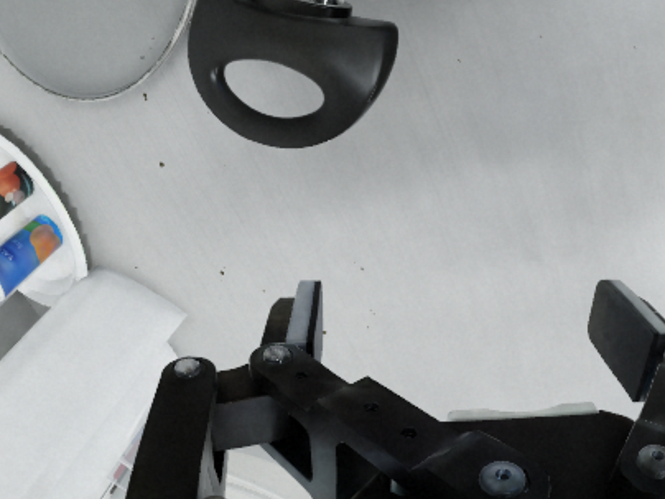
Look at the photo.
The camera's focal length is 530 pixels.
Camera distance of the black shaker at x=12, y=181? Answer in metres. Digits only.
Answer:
0.433
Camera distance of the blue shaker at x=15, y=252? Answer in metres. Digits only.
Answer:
0.437
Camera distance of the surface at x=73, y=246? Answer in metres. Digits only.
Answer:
0.464
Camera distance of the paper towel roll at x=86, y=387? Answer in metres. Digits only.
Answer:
0.398
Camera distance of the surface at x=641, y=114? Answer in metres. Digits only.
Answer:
0.245
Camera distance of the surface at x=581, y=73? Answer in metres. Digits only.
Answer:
0.245
